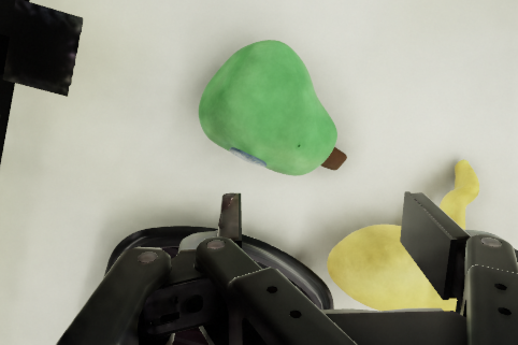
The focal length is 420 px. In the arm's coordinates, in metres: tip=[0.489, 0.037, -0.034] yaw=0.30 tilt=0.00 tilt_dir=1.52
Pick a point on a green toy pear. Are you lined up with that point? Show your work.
Green toy pear: pixel (253, 105)
Where the gripper would land: (296, 158)
Error right in the image ≈ -0.024 m
Error up in the image ≈ 0.033 m
Image right, in the arm's axes = (cos(yaw), sin(yaw)) = (cos(0.30), sin(0.30)) = (0.955, 0.296)
Image up, in the arm's axes = (-sin(yaw), cos(yaw)) = (-0.296, 0.955)
Move = error right × image right + error up × image up = -0.024 × (0.955, 0.296) + 0.033 × (-0.296, 0.955) = (-0.033, 0.024) m
Goal = tip + move = (0.489, 0.037) + (-0.033, 0.024) = (0.456, 0.061) m
Distance to move = √((-0.033)² + 0.024²) = 0.041 m
Lined up (within 0.02 m)? 0.041 ≥ 0.02, so no
